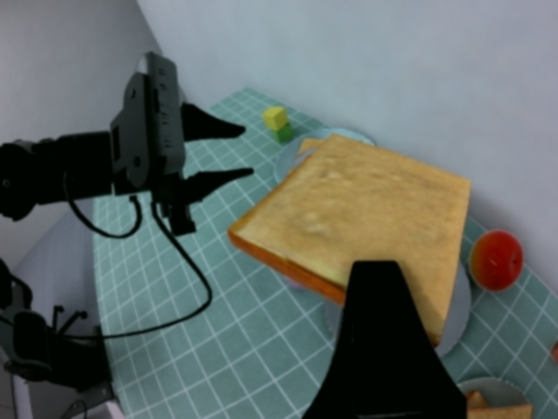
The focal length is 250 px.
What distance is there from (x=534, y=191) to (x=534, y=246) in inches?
3.33

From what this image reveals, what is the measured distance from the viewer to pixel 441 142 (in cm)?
28.9

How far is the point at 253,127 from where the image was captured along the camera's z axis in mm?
586

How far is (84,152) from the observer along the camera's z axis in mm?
150

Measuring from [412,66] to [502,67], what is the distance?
4.77 inches

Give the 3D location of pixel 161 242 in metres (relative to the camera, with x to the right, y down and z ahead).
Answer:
(-0.218, 0.062, 0.437)

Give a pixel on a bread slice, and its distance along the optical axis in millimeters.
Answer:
(332, 219), 130 millimeters

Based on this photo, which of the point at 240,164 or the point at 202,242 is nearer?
the point at 202,242

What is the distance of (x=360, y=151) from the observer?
0.167 metres

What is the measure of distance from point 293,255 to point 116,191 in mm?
154

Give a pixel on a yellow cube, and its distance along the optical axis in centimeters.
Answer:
[277,115], 46.5 centimeters

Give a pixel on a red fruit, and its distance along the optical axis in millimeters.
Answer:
[499, 255], 198 millimeters

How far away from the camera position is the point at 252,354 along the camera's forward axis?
11.09 inches

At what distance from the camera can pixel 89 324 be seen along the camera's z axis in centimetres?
121.2

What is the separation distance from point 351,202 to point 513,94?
8.77 inches

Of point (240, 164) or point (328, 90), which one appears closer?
point (328, 90)

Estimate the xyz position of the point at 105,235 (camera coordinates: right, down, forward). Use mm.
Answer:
(-126, 19, 154)

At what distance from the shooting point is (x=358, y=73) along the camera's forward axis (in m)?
0.347

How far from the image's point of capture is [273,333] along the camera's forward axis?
293 millimetres

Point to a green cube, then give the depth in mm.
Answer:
[286,131], 501 mm

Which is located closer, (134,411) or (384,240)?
(384,240)
